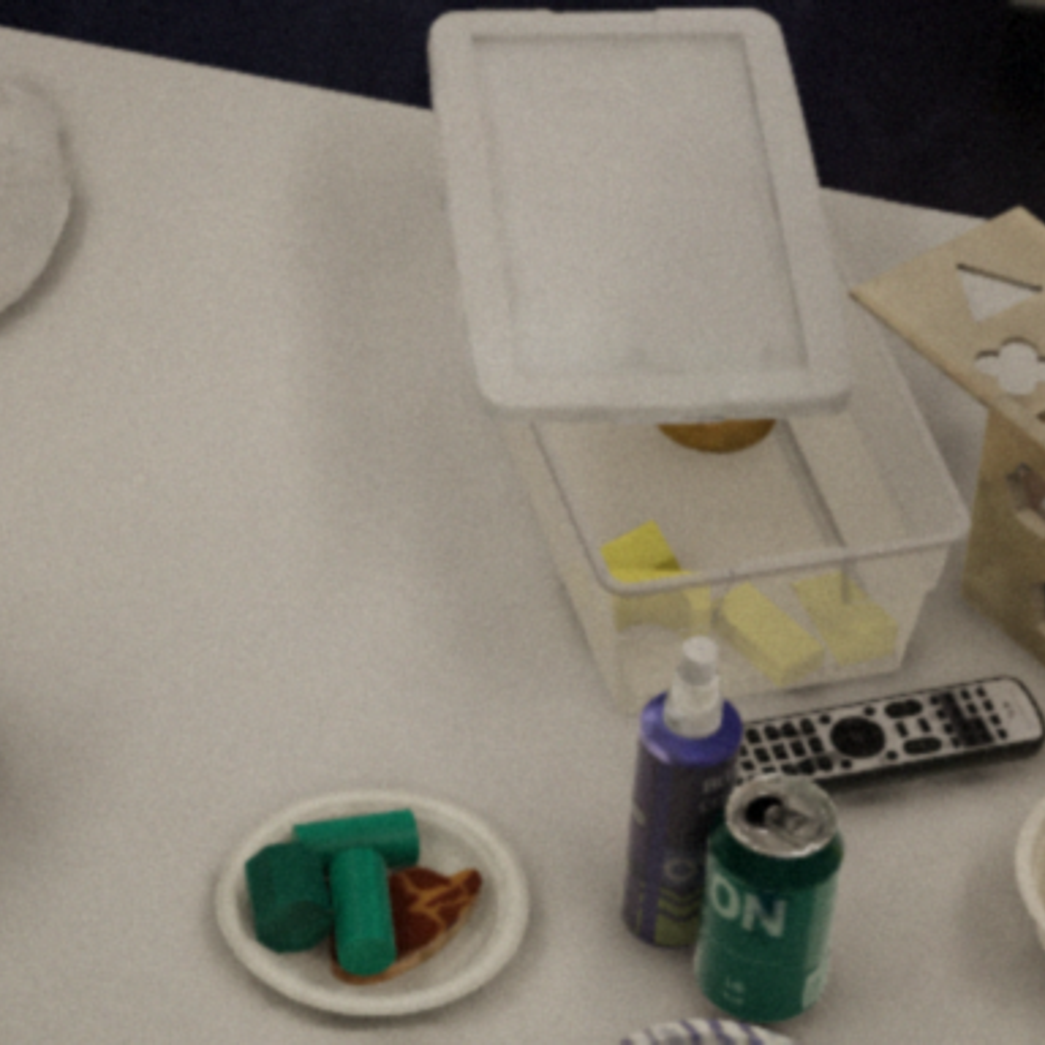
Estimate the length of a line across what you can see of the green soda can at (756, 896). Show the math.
Real size ≈ 6.6 cm
Opposite edges: (702, 889), (838, 907)
Size in the image = √((838 − 702)² + (907 − 889)²) = 137 px
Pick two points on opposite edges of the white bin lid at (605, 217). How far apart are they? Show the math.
Real size ≈ 20.6 cm
Opposite edges: (446, 232), (821, 198)
Size in the image = √((821 − 446)² + (232 − 198)²) = 377 px
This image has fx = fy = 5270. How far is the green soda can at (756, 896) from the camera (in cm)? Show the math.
Distance from the camera = focal length × real size ÷ size in the image = 5270 × 6.6 ÷ 137 = 253.9 cm
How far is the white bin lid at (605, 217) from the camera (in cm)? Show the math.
Distance from the camera = focal length × real size ÷ size in the image = 5270 × 20.6 ÷ 377 = 288.0 cm
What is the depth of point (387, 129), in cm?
307.1
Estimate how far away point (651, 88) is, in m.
2.922
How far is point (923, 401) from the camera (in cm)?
293.2
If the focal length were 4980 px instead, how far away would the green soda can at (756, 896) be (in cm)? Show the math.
Distance from the camera = focal length × real size ÷ size in the image = 4980 × 6.6 ÷ 137 = 239.9 cm
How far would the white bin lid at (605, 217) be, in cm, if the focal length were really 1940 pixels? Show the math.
Distance from the camera = focal length × real size ÷ size in the image = 1940 × 20.6 ÷ 377 = 106.0 cm
